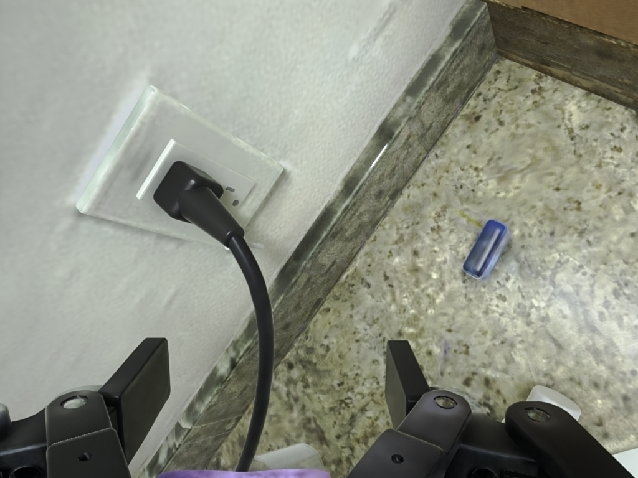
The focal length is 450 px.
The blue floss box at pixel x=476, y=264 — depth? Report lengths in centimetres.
~33.1 cm
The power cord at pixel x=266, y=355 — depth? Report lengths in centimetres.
~22.0 cm
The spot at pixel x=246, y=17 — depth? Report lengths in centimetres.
~21.2 cm
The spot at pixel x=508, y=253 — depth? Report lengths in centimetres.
~36.0 cm
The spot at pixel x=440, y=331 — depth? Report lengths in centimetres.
~37.3 cm
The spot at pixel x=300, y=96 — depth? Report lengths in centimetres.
~26.8 cm
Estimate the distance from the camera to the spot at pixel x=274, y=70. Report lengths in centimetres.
~24.2 cm
